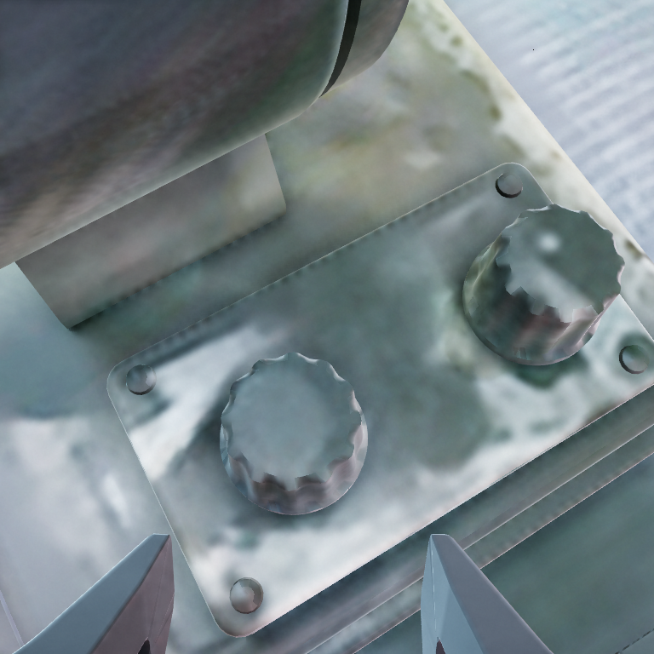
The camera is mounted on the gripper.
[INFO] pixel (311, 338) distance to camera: 14.2 centimeters
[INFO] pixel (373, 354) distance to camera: 14.2 centimeters
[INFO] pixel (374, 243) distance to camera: 15.0 centimeters
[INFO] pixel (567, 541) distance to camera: 20.3 centimeters
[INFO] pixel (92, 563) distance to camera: 14.4 centimeters
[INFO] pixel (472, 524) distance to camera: 14.9 centimeters
